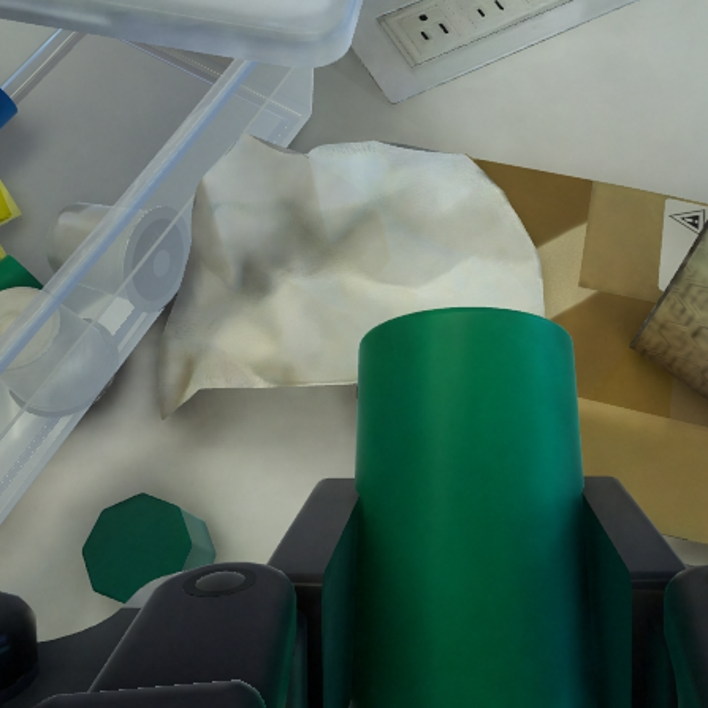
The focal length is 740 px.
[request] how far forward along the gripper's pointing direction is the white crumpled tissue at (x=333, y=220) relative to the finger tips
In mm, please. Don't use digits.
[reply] Two hundred twelve millimetres.
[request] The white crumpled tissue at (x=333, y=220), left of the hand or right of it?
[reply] Left.
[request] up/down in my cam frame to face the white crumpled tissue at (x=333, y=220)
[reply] Up.
